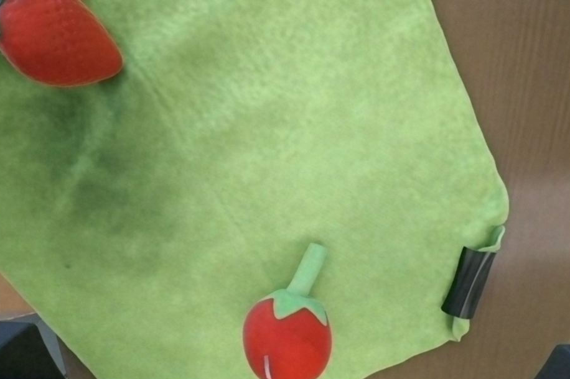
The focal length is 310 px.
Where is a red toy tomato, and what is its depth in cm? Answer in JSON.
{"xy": [300, 356], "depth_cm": 14.8}
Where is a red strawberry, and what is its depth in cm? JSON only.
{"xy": [73, 53], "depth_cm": 12.6}
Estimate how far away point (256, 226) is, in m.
0.18
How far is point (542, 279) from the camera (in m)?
0.20
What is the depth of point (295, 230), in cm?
18.2
